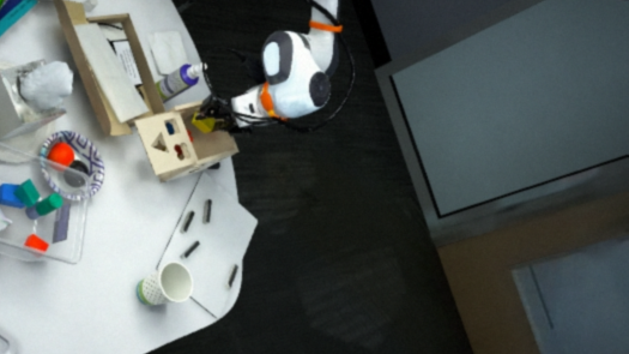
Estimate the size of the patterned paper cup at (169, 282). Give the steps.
Real size: about 13.0 cm
Endpoints: (135, 286), (192, 280)
Size in the image = sqrt((192 - 135)^2 + (286 - 280)^2) = 57 px
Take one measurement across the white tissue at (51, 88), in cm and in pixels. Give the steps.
Real size: about 7.7 cm
Endpoints: (35, 69), (62, 100)
Size in the image = sqrt((62 - 35)^2 + (100 - 69)^2) = 41 px
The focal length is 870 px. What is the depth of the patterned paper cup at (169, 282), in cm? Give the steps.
Distance = focal length * real size / size in the image = 870 * 13.0 / 57 = 198.4 cm
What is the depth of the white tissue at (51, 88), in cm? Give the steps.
Distance = focal length * real size / size in the image = 870 * 7.7 / 41 = 163.4 cm
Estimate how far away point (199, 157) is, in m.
2.138
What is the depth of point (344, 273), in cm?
358.8
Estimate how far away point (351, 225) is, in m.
3.701
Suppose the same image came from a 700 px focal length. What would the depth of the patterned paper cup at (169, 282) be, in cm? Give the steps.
Distance = focal length * real size / size in the image = 700 * 13.0 / 57 = 159.6 cm
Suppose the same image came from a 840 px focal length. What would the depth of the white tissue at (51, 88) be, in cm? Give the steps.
Distance = focal length * real size / size in the image = 840 * 7.7 / 41 = 157.8 cm
